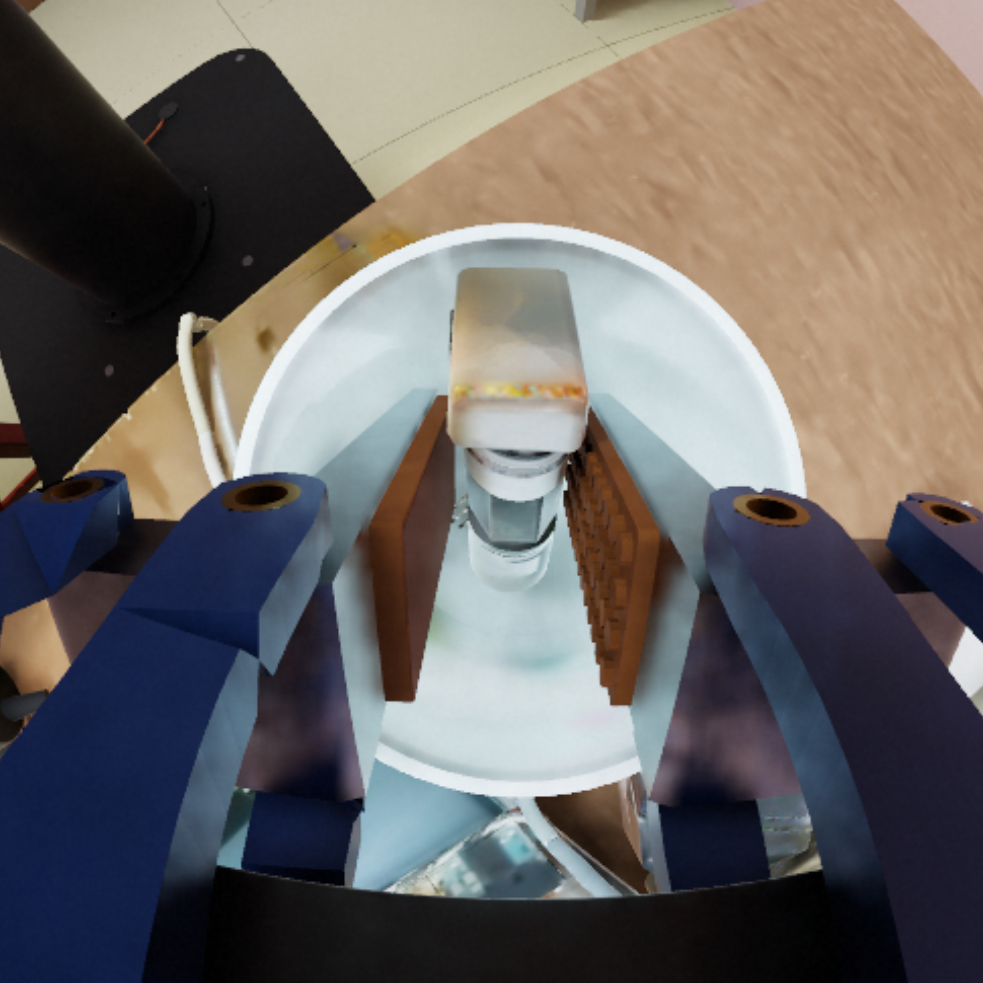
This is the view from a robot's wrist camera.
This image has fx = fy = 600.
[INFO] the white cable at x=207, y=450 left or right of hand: Left
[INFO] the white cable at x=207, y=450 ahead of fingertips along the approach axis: 5.9 cm
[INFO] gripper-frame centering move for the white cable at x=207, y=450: 9.0 cm left, 1.6 cm down
